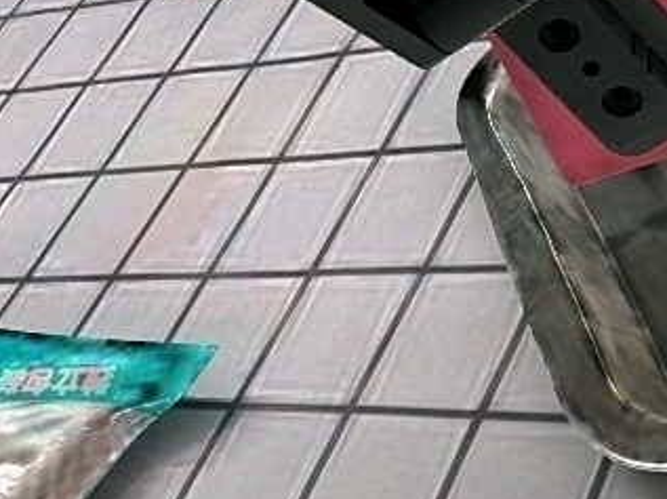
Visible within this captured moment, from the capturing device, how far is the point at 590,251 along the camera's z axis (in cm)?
45.7

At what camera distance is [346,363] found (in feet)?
1.597

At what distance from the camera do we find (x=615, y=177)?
480 mm

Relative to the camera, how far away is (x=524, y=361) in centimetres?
45.5

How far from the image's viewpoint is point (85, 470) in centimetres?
48.2

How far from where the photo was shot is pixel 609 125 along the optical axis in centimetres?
30.3

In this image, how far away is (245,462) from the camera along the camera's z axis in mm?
478

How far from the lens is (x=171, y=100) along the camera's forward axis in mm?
631

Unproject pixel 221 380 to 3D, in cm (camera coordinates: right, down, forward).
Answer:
(-2.9, 3.4, 50.7)

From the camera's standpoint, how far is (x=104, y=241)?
0.587 m
